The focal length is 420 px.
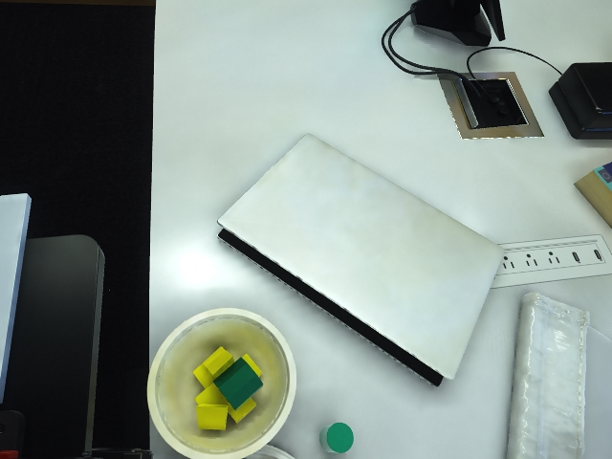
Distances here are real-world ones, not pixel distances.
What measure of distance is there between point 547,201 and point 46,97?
1.715 meters

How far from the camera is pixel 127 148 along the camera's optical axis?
1.515 metres

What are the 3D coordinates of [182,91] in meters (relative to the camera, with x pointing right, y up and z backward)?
(-0.208, 0.232, -0.698)

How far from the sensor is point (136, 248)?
1.343 metres

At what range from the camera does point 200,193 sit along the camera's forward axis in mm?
611

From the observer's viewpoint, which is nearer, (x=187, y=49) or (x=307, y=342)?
(x=307, y=342)

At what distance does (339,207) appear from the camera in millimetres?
587

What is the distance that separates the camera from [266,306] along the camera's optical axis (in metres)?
0.544

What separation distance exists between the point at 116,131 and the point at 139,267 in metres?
0.564

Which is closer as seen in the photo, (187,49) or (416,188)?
(416,188)

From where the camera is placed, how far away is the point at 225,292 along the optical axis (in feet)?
1.793

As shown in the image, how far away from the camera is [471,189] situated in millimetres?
669

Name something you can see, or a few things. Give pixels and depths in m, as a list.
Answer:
- yellow block [215, 412]: 0.424 m
- flat rectangular slab [298, 207]: 0.574 m
- dark green faceted block [231, 383]: 0.437 m
- green cylinder [338, 440]: 0.427 m

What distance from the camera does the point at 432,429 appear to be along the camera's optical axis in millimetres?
496

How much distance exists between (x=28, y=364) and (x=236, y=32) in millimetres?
655

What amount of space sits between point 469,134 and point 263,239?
427 mm

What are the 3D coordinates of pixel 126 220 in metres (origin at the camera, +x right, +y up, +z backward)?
(-0.597, 0.030, -1.384)
